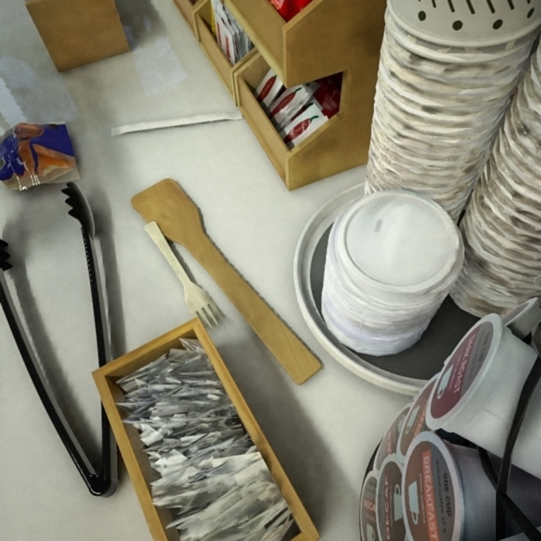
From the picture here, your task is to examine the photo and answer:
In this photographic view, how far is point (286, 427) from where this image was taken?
0.364 metres

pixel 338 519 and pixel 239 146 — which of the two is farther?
pixel 239 146

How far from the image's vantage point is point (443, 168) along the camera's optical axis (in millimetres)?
318

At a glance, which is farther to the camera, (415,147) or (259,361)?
(259,361)

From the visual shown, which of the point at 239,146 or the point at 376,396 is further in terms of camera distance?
the point at 239,146

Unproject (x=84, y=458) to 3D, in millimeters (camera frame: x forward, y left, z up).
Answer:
(348, 146, -148)

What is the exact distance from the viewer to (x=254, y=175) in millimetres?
520

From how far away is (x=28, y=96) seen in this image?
632 millimetres

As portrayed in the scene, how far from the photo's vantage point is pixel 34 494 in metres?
0.349

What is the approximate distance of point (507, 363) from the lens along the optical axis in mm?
148

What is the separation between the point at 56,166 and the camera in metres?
0.526

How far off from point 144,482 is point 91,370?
0.476 ft

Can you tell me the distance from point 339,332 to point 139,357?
0.162 m

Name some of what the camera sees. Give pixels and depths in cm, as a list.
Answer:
- white lid (389, 229): 31.6 cm
- snack bag (42, 150): 52.3 cm
- wooden utensil (167, 206): 49.5 cm

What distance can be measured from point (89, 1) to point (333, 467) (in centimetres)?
64.9

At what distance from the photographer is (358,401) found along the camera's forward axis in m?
0.372

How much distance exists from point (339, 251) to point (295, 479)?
179 millimetres

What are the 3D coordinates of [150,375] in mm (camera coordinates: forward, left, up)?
(337, 91, -79)
